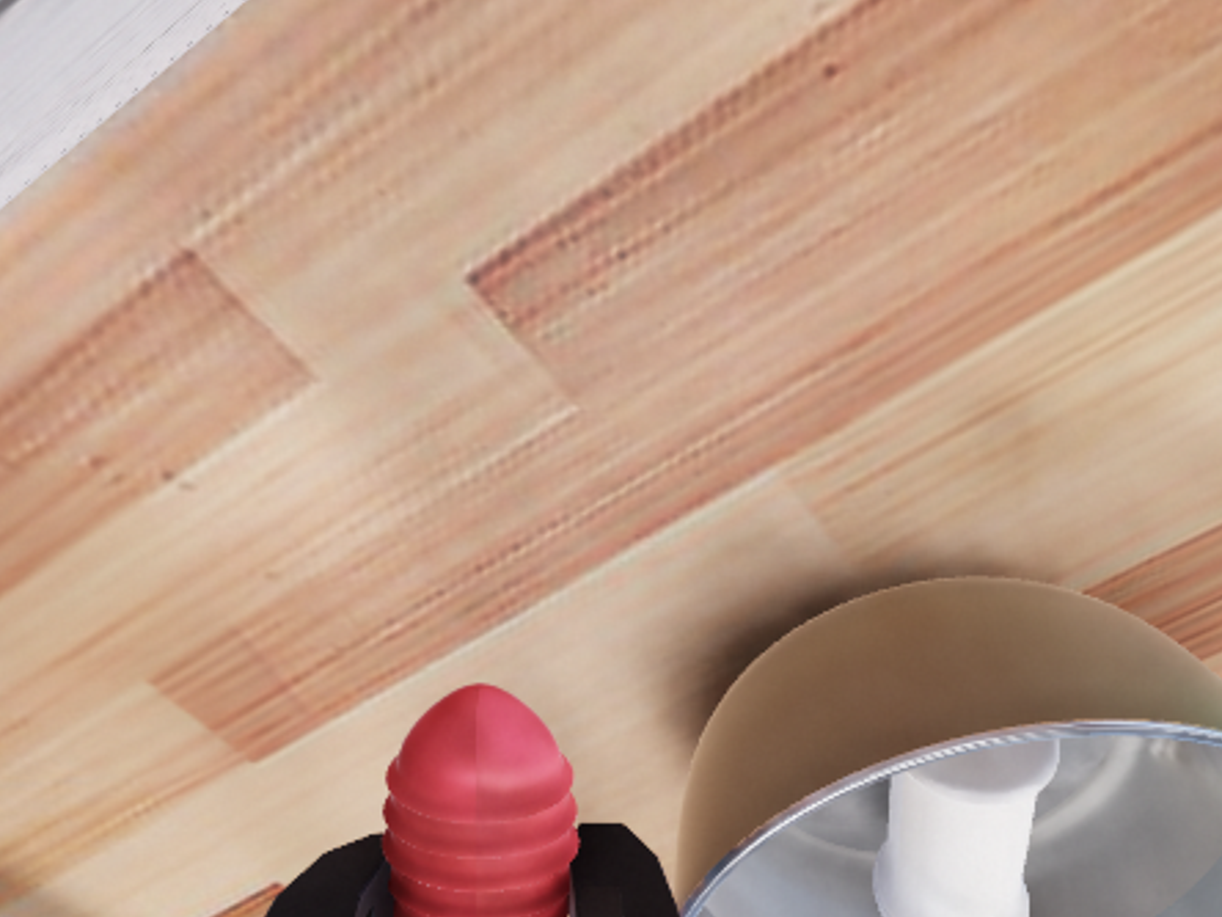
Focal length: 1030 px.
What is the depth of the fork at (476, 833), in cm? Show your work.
Real size ≈ 2.5 cm
Endpoints: (383, 833), (577, 833)
Apparent size = 577 - 383 = 194 px
Depth = focal length · real size / apparent size = 1030 · 2.5 / 194 = 13.3 cm
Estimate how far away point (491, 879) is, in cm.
12.8
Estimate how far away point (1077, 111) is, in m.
0.150
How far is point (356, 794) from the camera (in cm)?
21.9
